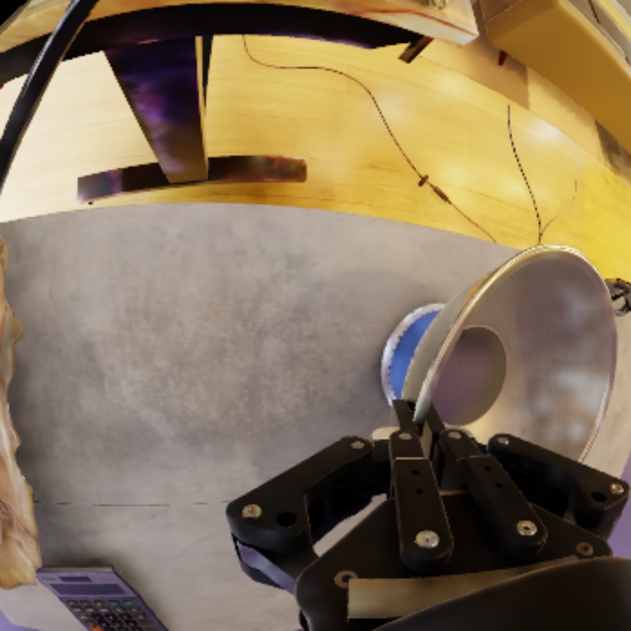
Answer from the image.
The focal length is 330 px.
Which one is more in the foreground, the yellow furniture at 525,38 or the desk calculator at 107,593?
The desk calculator is nearer the lens.
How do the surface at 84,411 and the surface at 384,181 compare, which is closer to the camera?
The surface at 84,411, I think.
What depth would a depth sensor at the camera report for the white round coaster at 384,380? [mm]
That's 246 mm.
